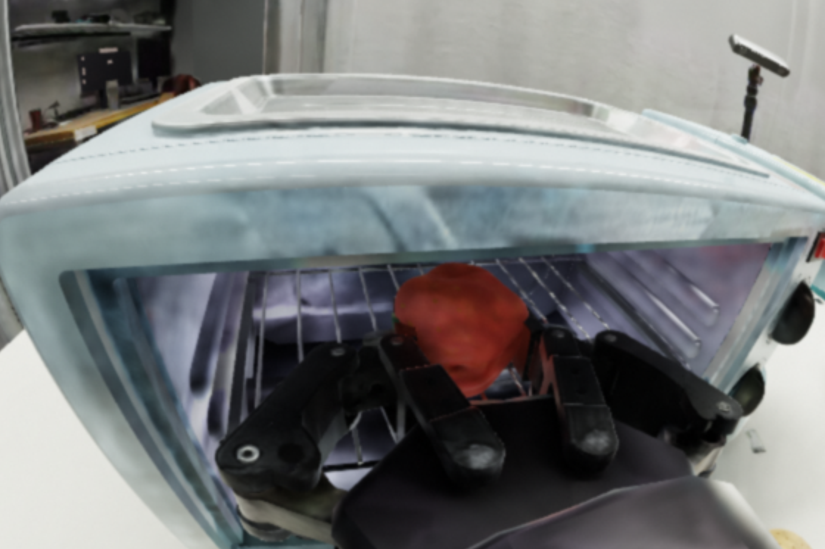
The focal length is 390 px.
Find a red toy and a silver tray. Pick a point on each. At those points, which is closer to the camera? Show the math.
Red toy: at (481, 336), depth: about 12.9 cm
Silver tray: at (357, 103), depth: about 16.5 cm
Depths: 12.9 < 16.5
Closer to the camera: red toy
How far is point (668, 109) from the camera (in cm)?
82.7
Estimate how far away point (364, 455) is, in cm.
19.1
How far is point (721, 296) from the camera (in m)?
0.145
